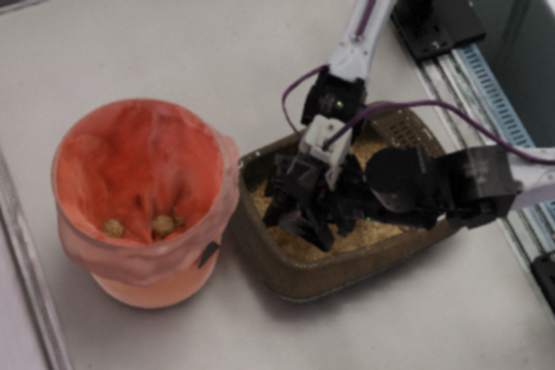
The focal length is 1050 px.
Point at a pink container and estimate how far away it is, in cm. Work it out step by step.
Location: (147, 130)
Opposite edges: (92, 272), (187, 108)
Span in the image = sqrt((187 - 92)^2 + (272 - 108)^2) = 190 px
Physical span ≈ 26.9 cm
Distance from the camera = focal length * physical span / span in the image = 1050 * 26.9 / 190 = 148.7 cm
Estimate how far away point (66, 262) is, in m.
1.644
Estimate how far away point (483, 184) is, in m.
1.169
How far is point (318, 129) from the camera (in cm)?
119.3
